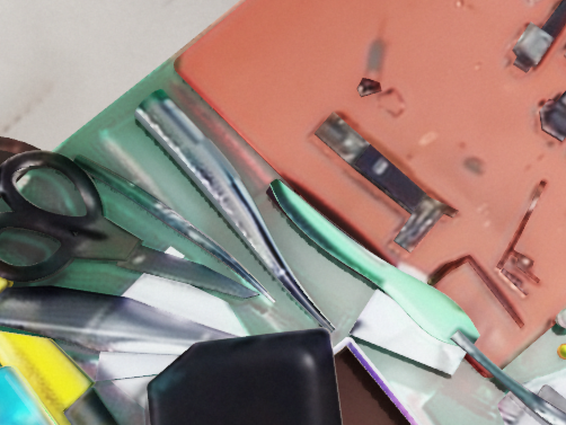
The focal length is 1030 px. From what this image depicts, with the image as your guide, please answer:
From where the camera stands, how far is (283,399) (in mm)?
453

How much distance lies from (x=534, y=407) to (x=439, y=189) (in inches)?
4.52

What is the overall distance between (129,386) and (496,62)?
0.24 meters

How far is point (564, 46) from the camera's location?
50.6 centimetres

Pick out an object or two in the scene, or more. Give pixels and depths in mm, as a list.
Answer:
- red mat (466, 25): 513 mm
- black scissors (89, 229): 519 mm

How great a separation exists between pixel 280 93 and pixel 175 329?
12.9cm

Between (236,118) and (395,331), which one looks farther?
(236,118)

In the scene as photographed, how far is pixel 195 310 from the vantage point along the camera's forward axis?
1.685ft

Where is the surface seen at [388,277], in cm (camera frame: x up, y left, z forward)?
(-3.1, -5.0, 48.7)

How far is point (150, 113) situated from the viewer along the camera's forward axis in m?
0.51

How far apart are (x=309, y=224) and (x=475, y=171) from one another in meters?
0.09

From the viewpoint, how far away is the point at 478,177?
502 millimetres

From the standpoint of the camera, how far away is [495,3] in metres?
0.51

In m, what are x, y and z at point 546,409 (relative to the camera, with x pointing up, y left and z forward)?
(-0.092, -0.123, 0.471)

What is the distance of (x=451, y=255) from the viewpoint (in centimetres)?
49.9

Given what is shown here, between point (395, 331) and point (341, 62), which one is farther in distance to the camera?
point (341, 62)

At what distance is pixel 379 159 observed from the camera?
505mm
